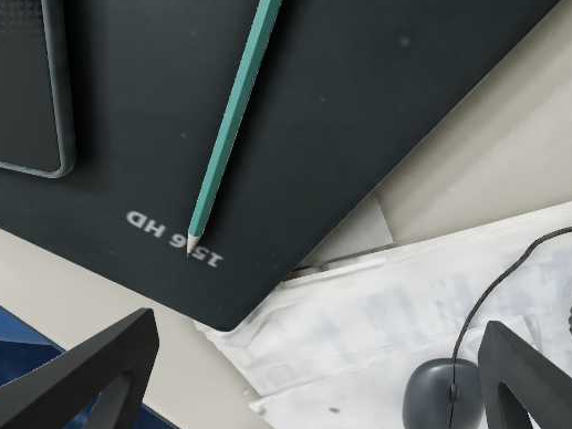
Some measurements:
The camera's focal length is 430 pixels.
camera to the black mouse cable located at (486, 293) distance pls
a. 48.5 cm b. 23.9 cm c. 11.8 cm d. 98.3 cm
b.
Which has the lower depth value, the green pencil located at (219, 160) or the dark grey mouse located at (438, 417)?
a. the dark grey mouse b. the green pencil
b.
Work out how far point (391, 264) is from the camera's viewpoint.
a. 23.8 cm b. 53.3 cm c. 15.9 cm d. 35.6 cm
a.
what depth is point (113, 7) at
a. 16.3 cm b. 28.8 cm
a.
Judging by depth only, is point (159, 425) nearer to the viewer than point (234, 174)?
a. No b. Yes
a.
Estimate the distance between the camera and point (1, 292).
a. 29.9 cm b. 7.3 cm c. 60.4 cm d. 14.8 cm
a.
Distance of point (303, 100) from the lens?
a. 50.7 cm b. 24.7 cm c. 35.4 cm d. 17.3 cm
d.
Say whether point (434, 136) is located less than 30 cm from the camera that shot this.
a. No b. Yes
b.
